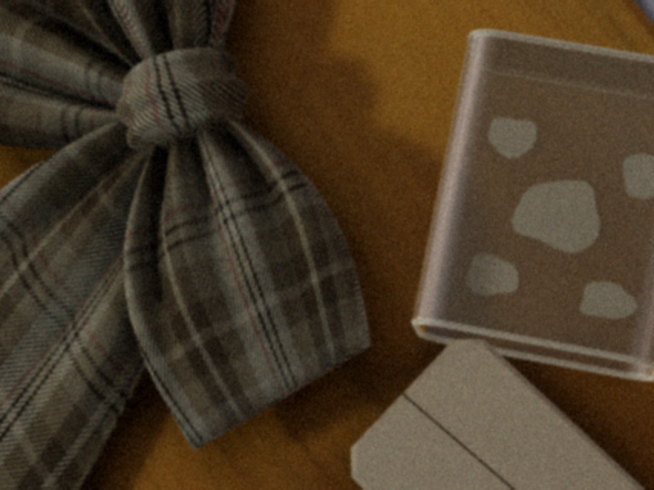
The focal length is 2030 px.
<question>How far does the camera sit from the clear plastic box near x=582, y=250? Answer in a sentence.</question>
<answer>The camera is 37.8 centimetres from the clear plastic box near x=582, y=250.</answer>
<question>From the camera's point of view, is the surface at x=14, y=94 more than 100 centimetres away? True or false?</question>
<answer>false</answer>
<question>From where this photo was taken, how far away is the surface at x=150, y=118? Answer in a sentence.</question>
<answer>The surface at x=150, y=118 sits about 39.0 centimetres away.</answer>
<question>Along the viewing direction, how far away is the surface at x=192, y=256? Tell me briefly.</question>
<answer>About 38.3 centimetres.</answer>
<question>Can you tell how far the surface at x=160, y=133 is from the camera? Answer in a sentence.</question>
<answer>It's 39.2 centimetres away.</answer>
<question>Tell me the distance from the viewpoint to the surface at x=146, y=205. Answer in a sentence.</question>
<answer>Its depth is about 39.2 centimetres.</answer>
<question>How far does the surface at x=150, y=118 sit from the surface at x=94, y=141? Tell me briefly.</question>
<answer>roughly 2.3 centimetres</answer>
